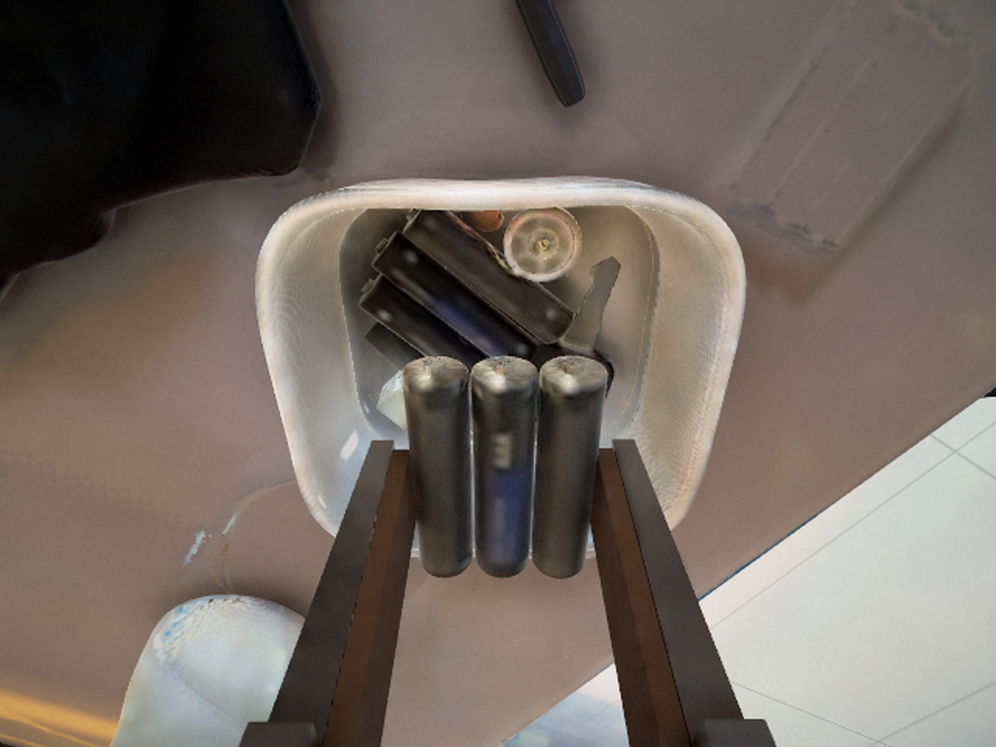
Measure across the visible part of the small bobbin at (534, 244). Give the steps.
True size ≈ 1.7 cm
Edge pixels: (504, 247), (581, 241)
Apparent size = √((581 − 504)² + (247 − 241)²) = 77 px
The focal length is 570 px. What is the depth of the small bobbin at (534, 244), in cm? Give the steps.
Distance from the camera = focal length × true size ÷ apparent size = 570 × 1.7 ÷ 77 = 12.6 cm
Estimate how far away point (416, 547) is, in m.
0.135
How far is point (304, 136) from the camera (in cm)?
11.5
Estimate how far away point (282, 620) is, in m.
0.202
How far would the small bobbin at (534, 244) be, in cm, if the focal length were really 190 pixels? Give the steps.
Distance from the camera = focal length × true size ÷ apparent size = 190 × 1.7 ÷ 77 = 4.2 cm
